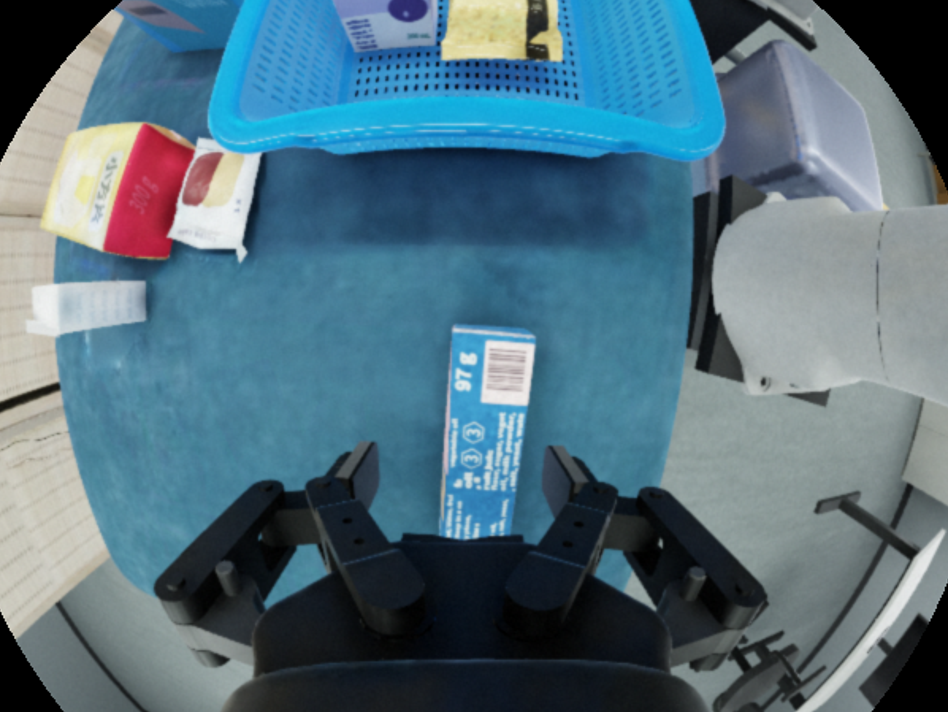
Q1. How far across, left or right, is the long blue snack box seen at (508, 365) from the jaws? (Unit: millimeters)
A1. right 27 mm

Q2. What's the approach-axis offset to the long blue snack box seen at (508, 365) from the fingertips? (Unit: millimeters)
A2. roughly 61 mm

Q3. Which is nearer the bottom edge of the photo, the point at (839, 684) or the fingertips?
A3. the point at (839, 684)

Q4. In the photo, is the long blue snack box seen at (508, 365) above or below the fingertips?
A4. above

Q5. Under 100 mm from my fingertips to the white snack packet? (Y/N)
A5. N

